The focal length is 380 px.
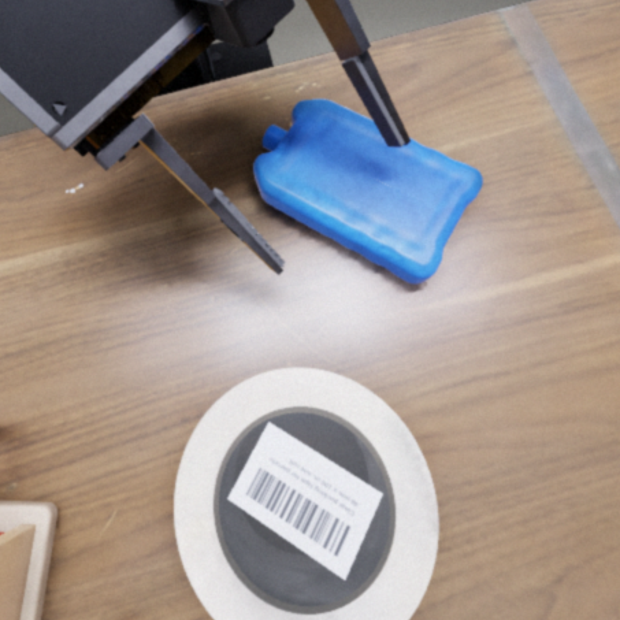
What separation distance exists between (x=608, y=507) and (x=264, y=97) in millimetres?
335

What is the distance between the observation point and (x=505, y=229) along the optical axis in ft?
0.862

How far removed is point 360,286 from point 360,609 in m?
0.158

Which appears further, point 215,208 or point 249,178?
point 249,178

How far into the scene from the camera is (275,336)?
24.3 cm

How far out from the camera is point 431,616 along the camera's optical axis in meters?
0.223

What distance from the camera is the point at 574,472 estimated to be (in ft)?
0.782

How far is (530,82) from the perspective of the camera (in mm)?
285

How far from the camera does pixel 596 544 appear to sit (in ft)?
0.764

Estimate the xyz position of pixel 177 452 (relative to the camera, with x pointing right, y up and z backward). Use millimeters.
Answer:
(-80, -83, -228)

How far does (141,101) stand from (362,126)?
15.1 centimetres

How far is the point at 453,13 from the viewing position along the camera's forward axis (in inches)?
53.27

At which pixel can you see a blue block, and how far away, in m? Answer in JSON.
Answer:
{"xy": [414, 218], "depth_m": 0.232}

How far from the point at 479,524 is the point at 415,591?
71 mm

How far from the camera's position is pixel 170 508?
223mm

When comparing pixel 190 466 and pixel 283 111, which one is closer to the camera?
pixel 190 466

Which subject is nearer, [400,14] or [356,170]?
[356,170]

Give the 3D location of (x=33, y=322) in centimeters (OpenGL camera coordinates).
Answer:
(-18.6, -0.8, -23.6)
